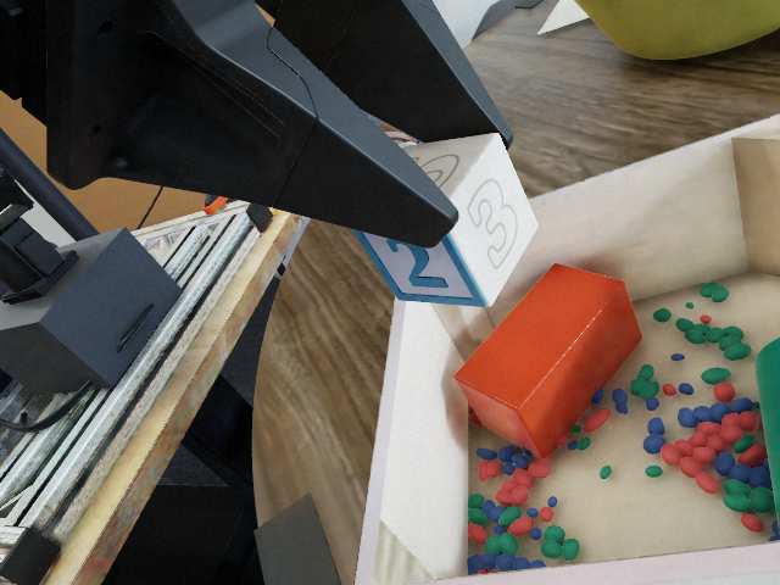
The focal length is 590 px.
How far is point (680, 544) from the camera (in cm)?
15.8
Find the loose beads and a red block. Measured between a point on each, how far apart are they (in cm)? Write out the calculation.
Loose beads: pixel (740, 474), depth ≈ 16.1 cm
Red block: pixel (538, 362), depth ≈ 18.7 cm
Offset in the image plane ≈ 5.6 cm
Depth offset = 18.7 − 16.1 = 2.6 cm
Distance = √(offset in the image plane² + depth offset²) = √(5.6² + 2.6²) = 6.2 cm
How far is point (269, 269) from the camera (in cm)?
75.6
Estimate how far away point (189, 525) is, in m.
1.453
